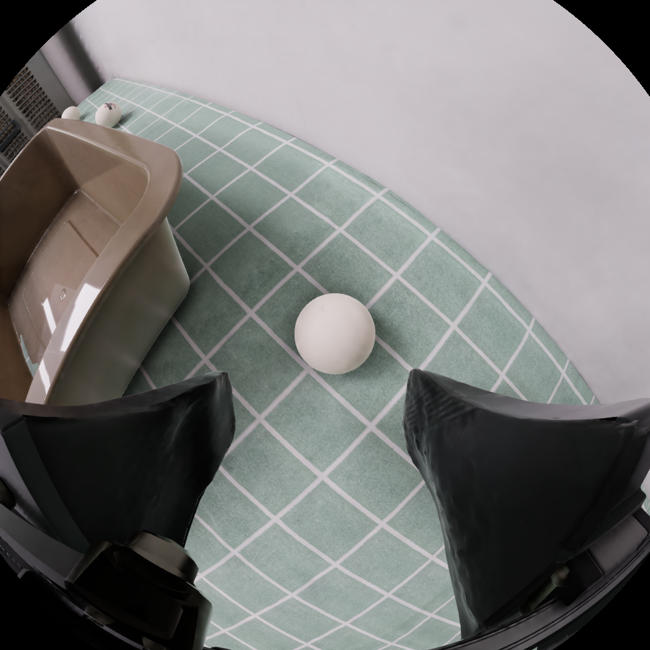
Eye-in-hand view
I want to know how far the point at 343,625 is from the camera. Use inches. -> I'd estimate 4.1 inches.
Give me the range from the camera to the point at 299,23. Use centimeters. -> Approximately 9.4 centimeters.
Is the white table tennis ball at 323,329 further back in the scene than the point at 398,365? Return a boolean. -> false
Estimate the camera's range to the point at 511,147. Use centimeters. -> The point at 511,147 sits about 9.1 centimeters away.
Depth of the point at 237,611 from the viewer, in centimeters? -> Maybe 10.7 centimeters.
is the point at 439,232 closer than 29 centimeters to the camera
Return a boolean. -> true
